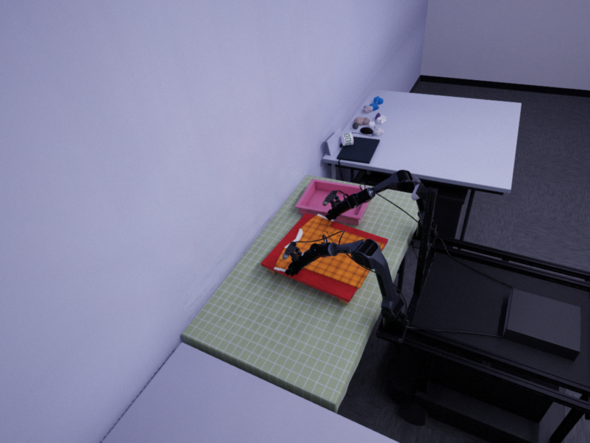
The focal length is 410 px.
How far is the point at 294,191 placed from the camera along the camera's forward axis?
100.55 inches

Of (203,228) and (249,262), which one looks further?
(249,262)

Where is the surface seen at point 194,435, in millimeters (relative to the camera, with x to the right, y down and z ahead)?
(-365, 775, 1480)

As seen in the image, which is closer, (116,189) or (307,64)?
(116,189)

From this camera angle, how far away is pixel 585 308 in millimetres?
1768

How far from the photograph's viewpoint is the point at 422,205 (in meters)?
1.985

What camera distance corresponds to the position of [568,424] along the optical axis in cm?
166.3

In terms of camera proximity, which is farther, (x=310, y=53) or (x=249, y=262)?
(x=310, y=53)

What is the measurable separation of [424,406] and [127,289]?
1570 mm

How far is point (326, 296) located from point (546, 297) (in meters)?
0.941

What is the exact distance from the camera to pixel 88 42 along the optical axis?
3.697 ft

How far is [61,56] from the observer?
42.12 inches

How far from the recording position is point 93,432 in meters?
1.482

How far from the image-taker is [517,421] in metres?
1.876

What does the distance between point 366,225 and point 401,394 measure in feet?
2.946

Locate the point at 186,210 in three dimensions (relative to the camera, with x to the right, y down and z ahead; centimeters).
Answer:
(-44.4, -4.4, 167.6)

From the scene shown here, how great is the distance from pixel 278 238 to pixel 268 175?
34.9 cm
